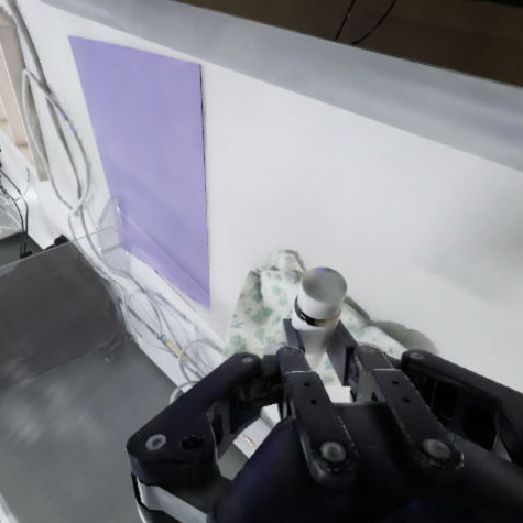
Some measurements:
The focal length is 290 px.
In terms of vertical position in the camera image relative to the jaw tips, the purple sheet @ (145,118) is further up.
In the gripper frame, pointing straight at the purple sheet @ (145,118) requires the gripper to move up.
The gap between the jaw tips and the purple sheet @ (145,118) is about 14 inches.
